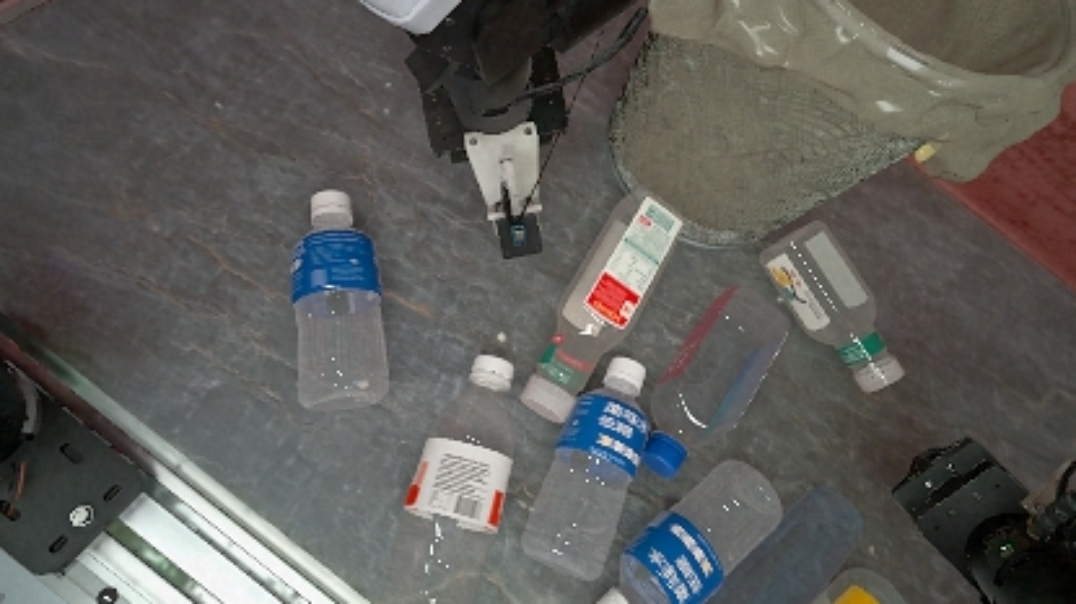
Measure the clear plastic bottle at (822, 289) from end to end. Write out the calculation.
True span ≈ 14.4 cm
Edge pixels: (787, 235), (876, 369)
Apparent span = √((876 − 787)² + (369 − 235)²) = 161 px
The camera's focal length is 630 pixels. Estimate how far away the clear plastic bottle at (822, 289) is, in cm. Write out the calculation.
Depth = focal length × true span ÷ apparent span = 630 × 14.4 ÷ 161 = 56.3 cm
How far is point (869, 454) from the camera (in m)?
0.58
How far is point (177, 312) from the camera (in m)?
0.46
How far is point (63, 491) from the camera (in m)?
0.38
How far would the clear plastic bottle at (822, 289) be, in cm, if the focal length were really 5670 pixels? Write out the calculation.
Depth = focal length × true span ÷ apparent span = 5670 × 14.4 ÷ 161 = 507.1 cm
